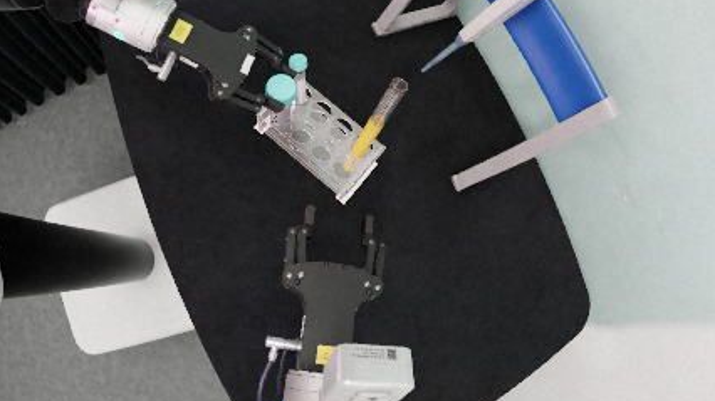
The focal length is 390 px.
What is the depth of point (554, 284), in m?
0.54
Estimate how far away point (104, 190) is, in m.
1.03
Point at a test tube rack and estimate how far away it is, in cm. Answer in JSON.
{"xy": [319, 155], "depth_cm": 54.3}
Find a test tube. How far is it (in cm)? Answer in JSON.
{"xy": [363, 145], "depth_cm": 47.5}
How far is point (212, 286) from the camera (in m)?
0.49
